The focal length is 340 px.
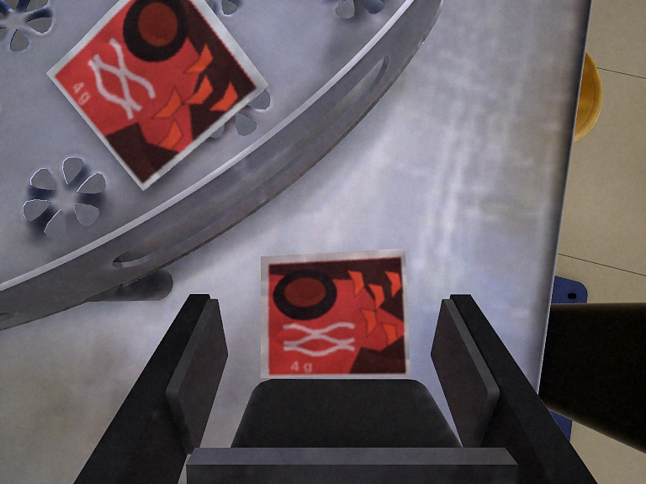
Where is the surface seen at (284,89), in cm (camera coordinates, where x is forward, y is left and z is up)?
(11.9, 1.3, 5.3)

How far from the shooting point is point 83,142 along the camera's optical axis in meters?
0.12

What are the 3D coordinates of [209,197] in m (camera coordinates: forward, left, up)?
(0.086, 0.029, 0.011)

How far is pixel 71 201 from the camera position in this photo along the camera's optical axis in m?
0.11

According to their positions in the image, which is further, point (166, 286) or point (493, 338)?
point (166, 286)

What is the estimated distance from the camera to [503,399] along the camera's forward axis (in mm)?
81

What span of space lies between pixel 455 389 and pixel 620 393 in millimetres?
440

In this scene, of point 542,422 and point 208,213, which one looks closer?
point 542,422

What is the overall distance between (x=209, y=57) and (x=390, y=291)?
0.355 ft

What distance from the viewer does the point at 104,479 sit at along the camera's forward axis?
0.06m

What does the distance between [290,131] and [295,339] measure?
82 millimetres

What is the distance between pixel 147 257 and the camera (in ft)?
0.33

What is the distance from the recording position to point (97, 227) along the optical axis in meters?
0.11

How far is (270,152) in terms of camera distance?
0.09 m

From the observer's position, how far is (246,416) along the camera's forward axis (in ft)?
0.12

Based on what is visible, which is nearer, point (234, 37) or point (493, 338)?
point (493, 338)

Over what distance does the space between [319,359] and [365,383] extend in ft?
0.31
